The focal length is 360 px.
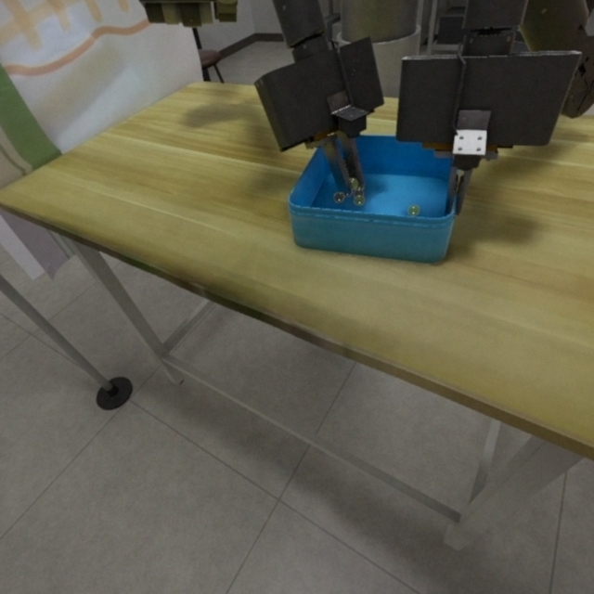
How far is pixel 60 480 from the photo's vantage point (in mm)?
1051

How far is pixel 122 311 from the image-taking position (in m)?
0.93

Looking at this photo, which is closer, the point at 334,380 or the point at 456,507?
the point at 456,507

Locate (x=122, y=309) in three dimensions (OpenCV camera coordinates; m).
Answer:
(-0.441, 0.032, 0.920)

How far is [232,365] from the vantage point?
4.085 feet

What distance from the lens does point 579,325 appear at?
34.6 cm

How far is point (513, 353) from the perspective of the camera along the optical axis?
0.34 m

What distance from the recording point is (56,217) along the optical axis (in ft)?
1.96

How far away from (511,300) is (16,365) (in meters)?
1.63

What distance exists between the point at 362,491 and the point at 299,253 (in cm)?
75.0

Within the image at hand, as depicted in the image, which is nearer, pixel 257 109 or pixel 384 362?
pixel 384 362

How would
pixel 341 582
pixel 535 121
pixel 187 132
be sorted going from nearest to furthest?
pixel 535 121 < pixel 187 132 < pixel 341 582

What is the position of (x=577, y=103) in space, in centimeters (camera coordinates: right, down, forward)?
(38.8, -26.8, 50.2)

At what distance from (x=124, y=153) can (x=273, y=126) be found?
45.9cm

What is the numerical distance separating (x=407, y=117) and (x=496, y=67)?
8.1cm

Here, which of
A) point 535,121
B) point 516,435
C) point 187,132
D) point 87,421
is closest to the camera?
point 535,121

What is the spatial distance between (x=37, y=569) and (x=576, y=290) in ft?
4.20

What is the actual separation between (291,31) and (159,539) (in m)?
1.10

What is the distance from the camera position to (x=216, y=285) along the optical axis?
1.454 feet

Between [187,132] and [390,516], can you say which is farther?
[390,516]

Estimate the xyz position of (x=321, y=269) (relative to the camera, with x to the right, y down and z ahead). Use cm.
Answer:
(3.0, -3.3, 44.0)

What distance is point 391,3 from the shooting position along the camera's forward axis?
2.267 ft

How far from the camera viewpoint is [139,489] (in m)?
1.01
